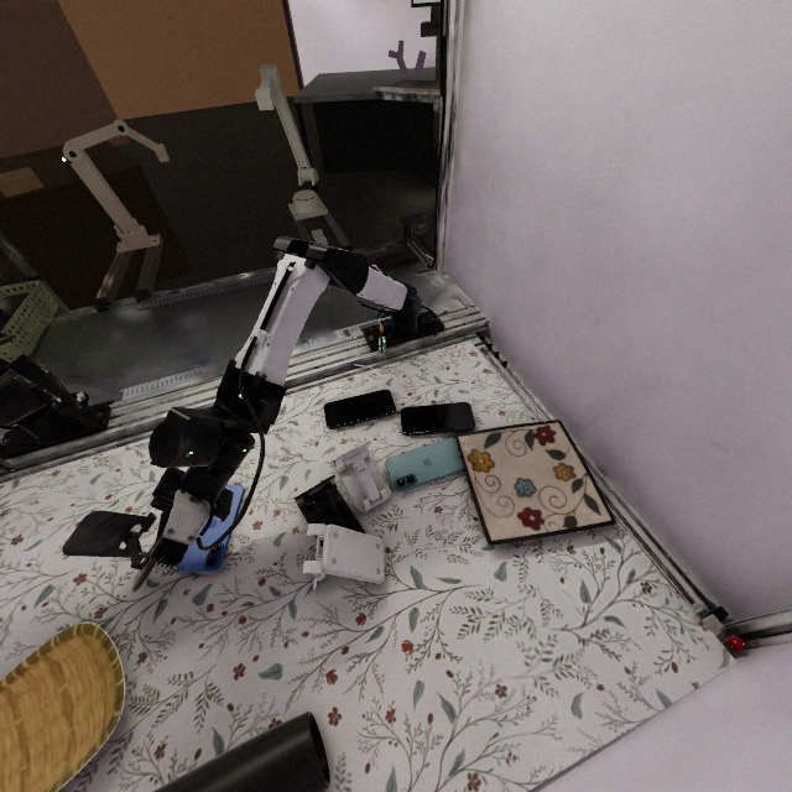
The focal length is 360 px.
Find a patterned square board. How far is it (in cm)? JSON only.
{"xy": [547, 489], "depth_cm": 62.4}
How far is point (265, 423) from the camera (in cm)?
50.2
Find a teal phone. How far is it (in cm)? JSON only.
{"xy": [439, 467], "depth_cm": 66.3}
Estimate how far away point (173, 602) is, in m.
0.55
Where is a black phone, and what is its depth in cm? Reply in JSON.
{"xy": [425, 418], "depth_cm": 73.5}
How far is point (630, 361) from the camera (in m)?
0.57
